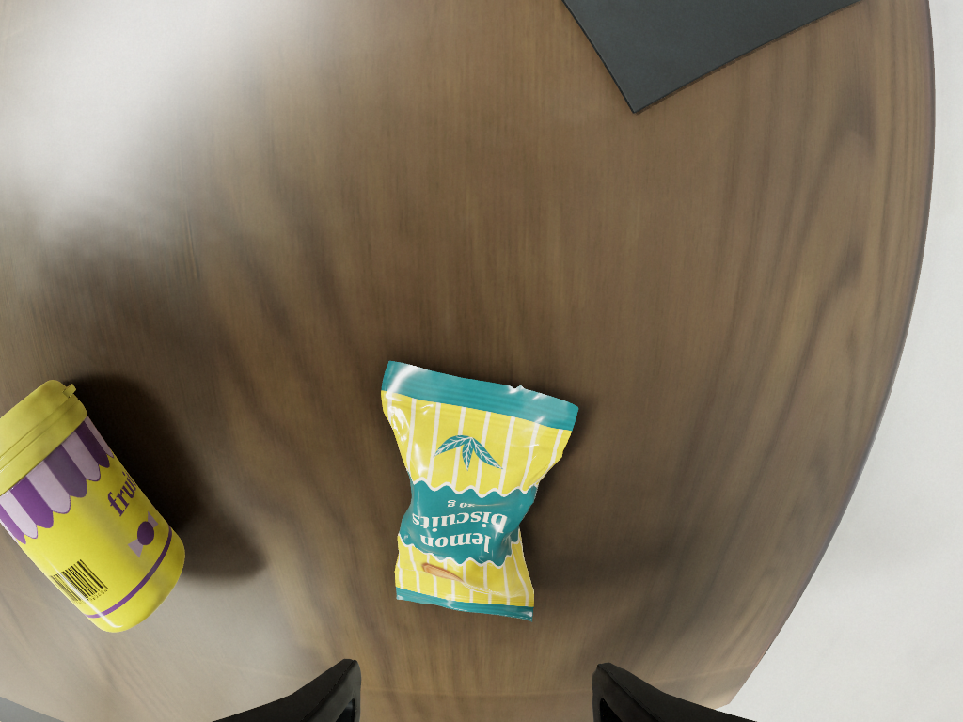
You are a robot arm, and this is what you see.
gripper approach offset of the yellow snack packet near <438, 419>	39 millimeters
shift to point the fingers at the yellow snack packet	left by 13 millimeters, then up by 77 millimeters
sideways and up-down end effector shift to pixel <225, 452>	left by 100 millimeters, then up by 60 millimeters
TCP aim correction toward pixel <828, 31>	right by 155 millimeters, then up by 243 millimeters
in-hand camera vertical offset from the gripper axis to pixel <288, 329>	up by 107 millimeters
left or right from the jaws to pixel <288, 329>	left
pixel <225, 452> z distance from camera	170 millimeters
